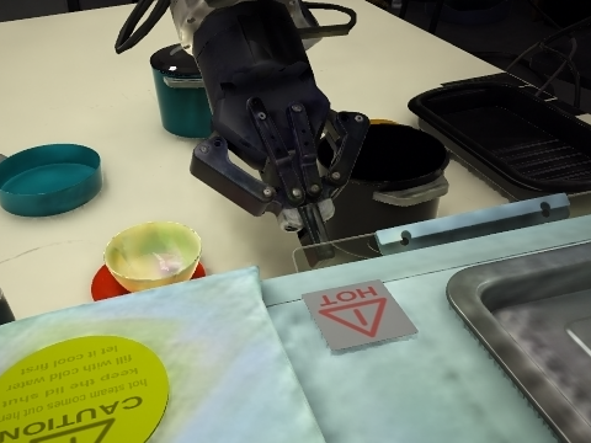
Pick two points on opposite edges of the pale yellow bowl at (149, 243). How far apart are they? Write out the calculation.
True size ≈ 8.1 cm
Opposite edges: (106, 265), (201, 243)
Apparent size = sqrt((201 - 106)^2 + (265 - 243)^2) = 98 px
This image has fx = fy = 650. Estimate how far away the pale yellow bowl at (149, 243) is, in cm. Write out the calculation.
Depth = focal length * true size / apparent size = 650 * 8.1 / 98 = 53.7 cm
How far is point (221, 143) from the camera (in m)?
0.415
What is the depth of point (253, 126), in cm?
42.4
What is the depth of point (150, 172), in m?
0.721
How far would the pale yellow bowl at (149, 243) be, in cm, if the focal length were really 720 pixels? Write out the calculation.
Depth = focal length * true size / apparent size = 720 * 8.1 / 98 = 59.5 cm
